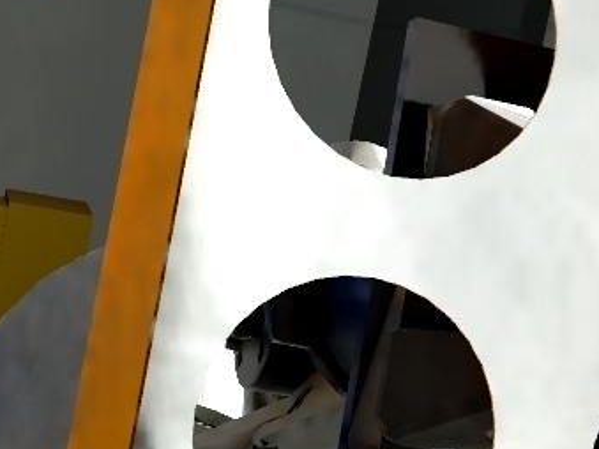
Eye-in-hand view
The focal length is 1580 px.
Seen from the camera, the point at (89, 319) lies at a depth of 47.3 cm.
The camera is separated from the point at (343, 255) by 21.9 cm.
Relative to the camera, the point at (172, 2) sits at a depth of 20.8 cm.
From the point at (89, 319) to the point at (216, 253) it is 26.4 cm.
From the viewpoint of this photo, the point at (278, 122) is 21.8 cm away.
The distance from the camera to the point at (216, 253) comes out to 21.5 cm.
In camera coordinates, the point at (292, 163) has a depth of 21.8 cm.
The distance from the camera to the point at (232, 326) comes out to 21.5 cm.
